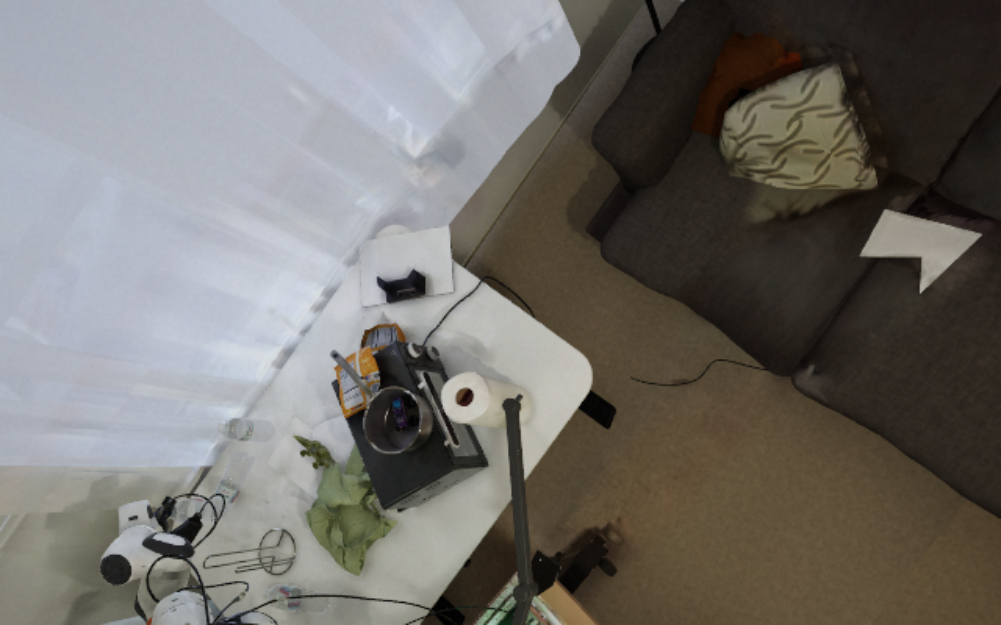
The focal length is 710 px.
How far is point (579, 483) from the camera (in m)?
2.48
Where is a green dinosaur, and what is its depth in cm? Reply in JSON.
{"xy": [321, 450], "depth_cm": 195.8}
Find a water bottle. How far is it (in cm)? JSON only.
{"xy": [241, 466], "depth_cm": 203.6}
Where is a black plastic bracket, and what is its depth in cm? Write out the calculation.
Location: (412, 282)
Opposite edges: (384, 290), (425, 281)
Span in the image = √((425 - 384)² + (290 - 281)²) = 42 px
True span ≈ 12.3 cm
Depth = focal length · true span / span in the image = 710 · 12.3 / 42 = 207.9 cm
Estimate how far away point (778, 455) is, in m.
2.27
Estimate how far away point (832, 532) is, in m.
2.17
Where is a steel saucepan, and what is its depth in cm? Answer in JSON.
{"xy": [379, 421], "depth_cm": 170.6}
